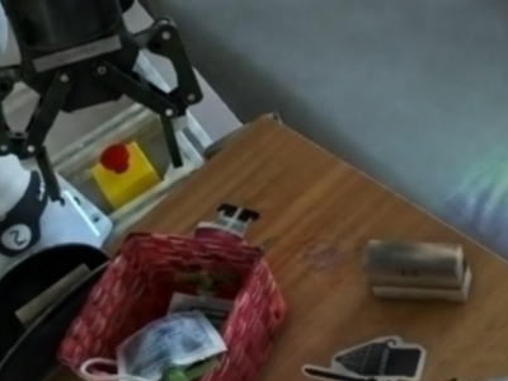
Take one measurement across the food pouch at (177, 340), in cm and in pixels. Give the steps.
Physical size ≈ 7.7 cm
Opposite edges: (118, 371), (210, 324)
Size in the image = √((210 − 118)² + (371 − 324)²) = 103 px
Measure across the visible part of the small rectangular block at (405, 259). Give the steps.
Physical size ≈ 7.7 cm
Opposite edges: (363, 257), (462, 262)
Size in the image = √((462 − 363)² + (262 − 257)²) = 99 px
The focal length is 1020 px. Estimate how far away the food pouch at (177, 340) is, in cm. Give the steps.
Distance = focal length × physical size / size in the image = 1020 × 7.7 / 103 = 76.3 cm
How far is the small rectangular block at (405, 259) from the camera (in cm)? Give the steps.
Distance = focal length × physical size / size in the image = 1020 × 7.7 / 99 = 79.3 cm
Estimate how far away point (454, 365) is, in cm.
77.1
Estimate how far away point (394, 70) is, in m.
1.830
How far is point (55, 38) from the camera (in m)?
0.660
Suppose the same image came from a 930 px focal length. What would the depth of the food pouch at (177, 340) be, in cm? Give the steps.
Distance = focal length × physical size / size in the image = 930 × 7.7 / 103 = 69.5 cm
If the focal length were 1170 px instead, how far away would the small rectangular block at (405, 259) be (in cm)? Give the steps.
Distance = focal length × physical size / size in the image = 1170 × 7.7 / 99 = 91.0 cm
